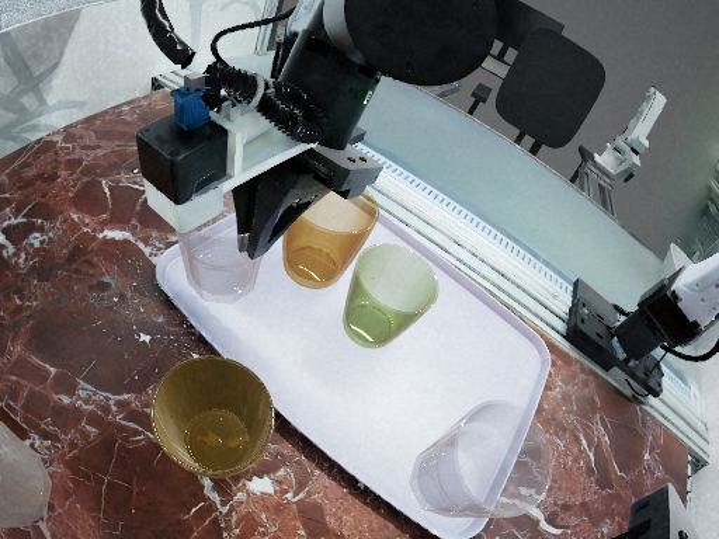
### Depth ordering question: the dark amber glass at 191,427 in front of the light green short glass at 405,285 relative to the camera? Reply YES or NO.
YES.

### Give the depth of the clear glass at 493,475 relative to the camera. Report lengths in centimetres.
About 25.3 cm.

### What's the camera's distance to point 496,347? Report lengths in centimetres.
About 38.6 cm.

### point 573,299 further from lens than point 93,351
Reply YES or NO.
YES.

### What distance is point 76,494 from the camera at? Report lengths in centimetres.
About 17.3 cm.

